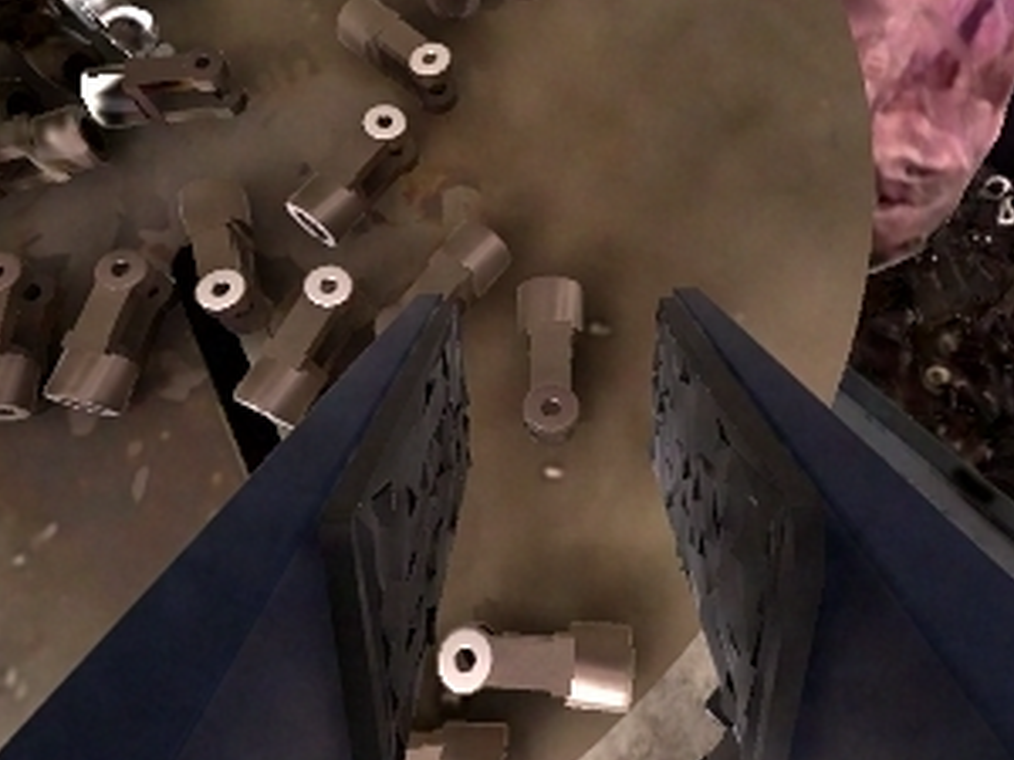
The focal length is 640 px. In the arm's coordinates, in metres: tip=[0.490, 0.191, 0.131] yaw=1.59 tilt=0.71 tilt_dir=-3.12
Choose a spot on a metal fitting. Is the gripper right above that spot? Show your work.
Metal fitting: pixel (559, 315)
Spot straight below the gripper: (558, 448)
Error right in the picture: about 0.000 m
Error up in the picture: about 0.024 m
Picture right, in the arm's axes = (cos(yaw), sin(yaw)) = (cos(1.59), sin(1.59)) = (-0.019, 1.000)
Picture up, in the arm's axes = (-sin(yaw), cos(yaw)) = (-1.000, -0.019)
Move = error right * picture right + error up * picture up = 0.000 * (-0.019, 1.000) + 0.024 * (-1.000, -0.019) = (-0.024, 0.000) m
Target = tip + move = (0.490, 0.191) + (-0.024, 0.000) = (0.466, 0.191) m
Distance to move = sqrt((-0.024)^2 + 0.000^2) = 0.024 m
Lined up (within 0.02 m)? 0.024 >= 0.02, so no
